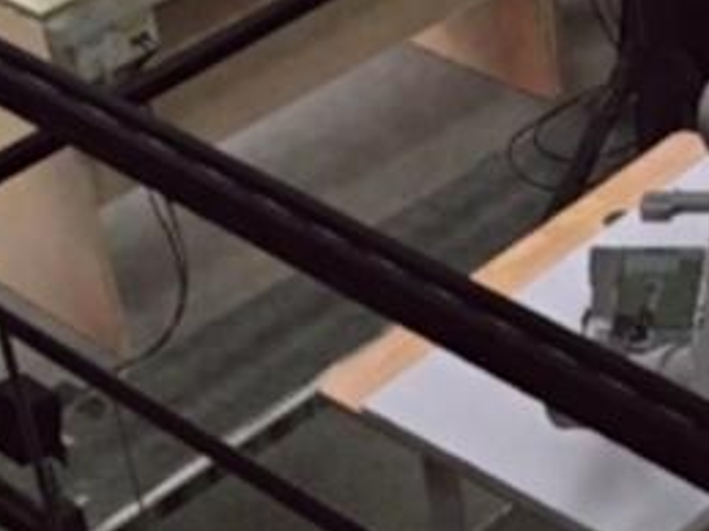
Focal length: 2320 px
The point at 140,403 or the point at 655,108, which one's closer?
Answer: the point at 140,403
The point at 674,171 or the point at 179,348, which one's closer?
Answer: the point at 674,171
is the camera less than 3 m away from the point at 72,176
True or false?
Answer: false
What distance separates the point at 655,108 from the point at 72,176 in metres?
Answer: roughly 1.16 m
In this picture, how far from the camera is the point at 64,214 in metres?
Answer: roughly 4.32 m
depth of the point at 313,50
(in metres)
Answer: roughly 4.48 m
